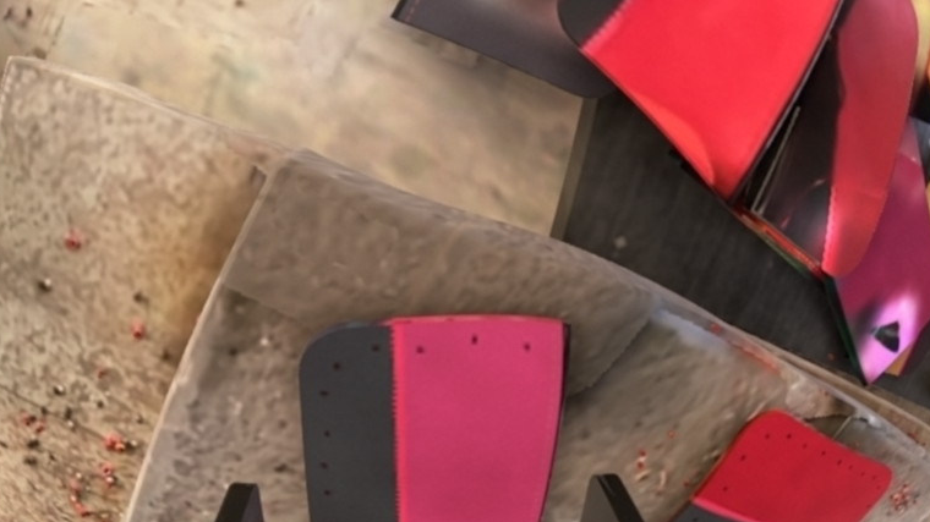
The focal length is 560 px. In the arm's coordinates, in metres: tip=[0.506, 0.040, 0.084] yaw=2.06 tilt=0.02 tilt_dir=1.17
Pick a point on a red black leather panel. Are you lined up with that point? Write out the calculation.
Red black leather panel: at (711, 42)
Going straight down, the gripper lands at: (421, 466)
Error right in the picture ≈ 0.075 m
Error up in the picture ≈ 0.115 m
Picture right, in the arm's axes = (cos(yaw), sin(yaw)) = (cos(2.06), sin(2.06)) = (-0.470, 0.883)
Picture up, in the arm's axes = (-sin(yaw), cos(yaw)) = (-0.883, -0.470)
Move = error right * picture right + error up * picture up = 0.075 * (-0.470, 0.883) + 0.115 * (-0.883, -0.470) = (-0.137, 0.012) m
Target = tip + move = (0.506, 0.040) + (-0.137, 0.012) = (0.369, 0.052) m
Length of the move = sqrt((-0.137)^2 + 0.012^2) = 0.138 m
Lined up (within 0.02 m)? 0.138 >= 0.02, so no
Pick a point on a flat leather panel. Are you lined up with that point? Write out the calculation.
Flat leather panel: at (454, 455)
Going straight down, the gripper lands at: (421, 466)
Error right in the picture ≈ 0.009 m
Error up in the picture ≈ 0.004 m
Picture right, in the arm's axes = (cos(yaw), sin(yaw)) = (cos(2.06), sin(2.06)) = (-0.470, 0.883)
Picture up, in the arm's axes = (-sin(yaw), cos(yaw)) = (-0.883, -0.470)
Move = error right * picture right + error up * picture up = 0.009 * (-0.470, 0.883) + 0.004 * (-0.883, -0.470) = (-0.008, 0.006) m
Target = tip + move = (0.506, 0.040) + (-0.008, 0.006) = (0.498, 0.046) m
Length of the move = sqrt((-0.008)^2 + 0.006^2) = 0.010 m
Lined up (within 0.02 m)? 0.010 < 0.02, so yes
